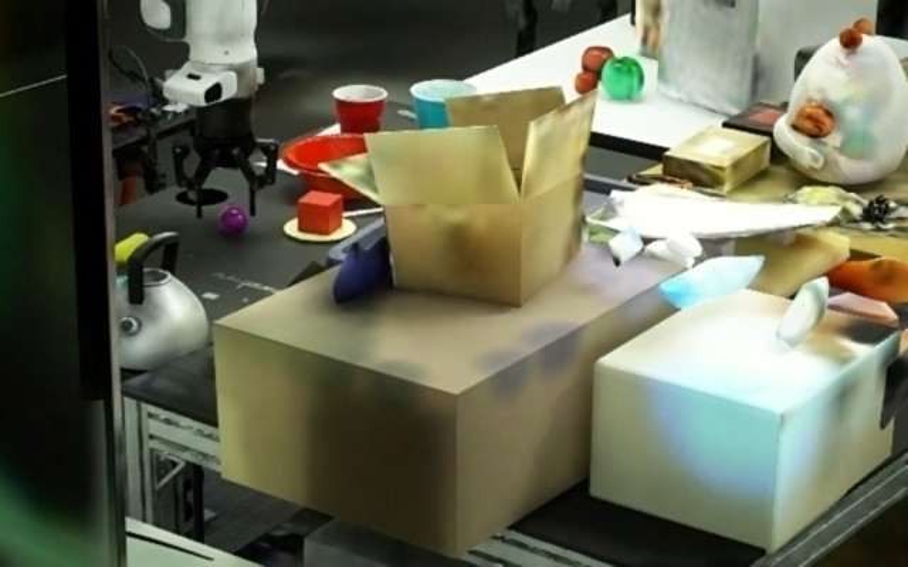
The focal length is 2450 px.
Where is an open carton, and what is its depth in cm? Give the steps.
Position in the image: (498, 247)
Opposite edges: (332, 174), (582, 201)
Size in the image = sqrt((582 - 332)^2 + (201 - 174)^2) = 251 px
True size: about 25.6 cm
Distance = focal length * true size / size in the image = 2450 * 25.6 / 251 = 249.9 cm
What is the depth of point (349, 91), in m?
3.578
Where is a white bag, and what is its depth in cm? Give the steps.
Position in the image: (854, 91)
Opposite edges: (790, 161), (904, 73)
Size in the image = sqrt((904 - 790)^2 + (161 - 73)^2) = 144 px
True size: about 19.6 cm
Distance = focal length * true size / size in the image = 2450 * 19.6 / 144 = 333.5 cm
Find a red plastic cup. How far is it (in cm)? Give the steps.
Position in the image: (349, 109)
Opposite edges: (336, 109), (382, 109)
Size in the image = 382 - 336 = 46 px
True size: about 6.7 cm
Distance = focal length * true size / size in the image = 2450 * 6.7 / 46 = 356.8 cm
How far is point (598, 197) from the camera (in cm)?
304.9
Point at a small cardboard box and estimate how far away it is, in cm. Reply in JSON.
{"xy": [707, 162], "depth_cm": 337.9}
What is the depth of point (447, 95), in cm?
353.5
